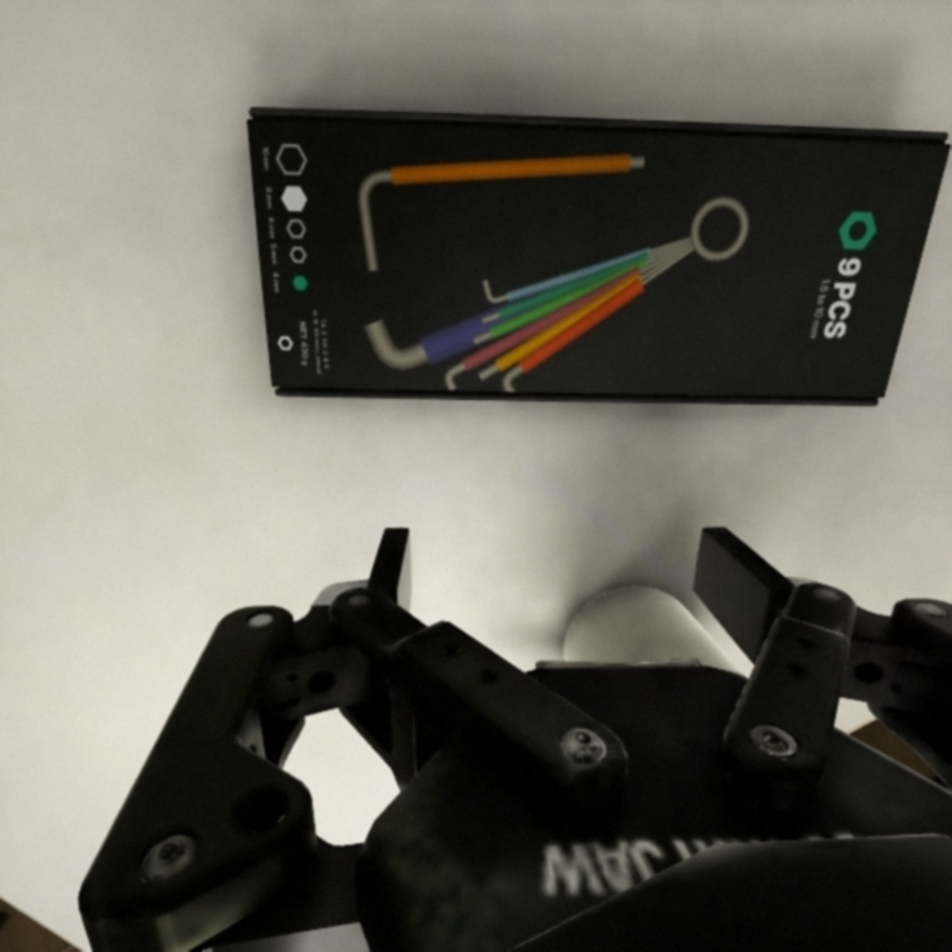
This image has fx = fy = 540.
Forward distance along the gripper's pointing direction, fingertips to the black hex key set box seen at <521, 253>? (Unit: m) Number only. 0.055
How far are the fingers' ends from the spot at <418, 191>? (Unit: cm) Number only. 12.8
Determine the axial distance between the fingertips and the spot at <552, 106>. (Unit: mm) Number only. 87
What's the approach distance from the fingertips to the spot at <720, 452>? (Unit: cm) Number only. 8.7
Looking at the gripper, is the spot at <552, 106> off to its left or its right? right
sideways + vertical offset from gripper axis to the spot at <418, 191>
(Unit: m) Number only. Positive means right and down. [-0.041, -0.108]
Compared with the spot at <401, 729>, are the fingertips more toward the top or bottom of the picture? top
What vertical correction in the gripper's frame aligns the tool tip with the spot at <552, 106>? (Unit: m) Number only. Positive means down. -0.143
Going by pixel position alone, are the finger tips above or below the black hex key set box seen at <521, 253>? below
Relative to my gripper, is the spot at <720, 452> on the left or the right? right
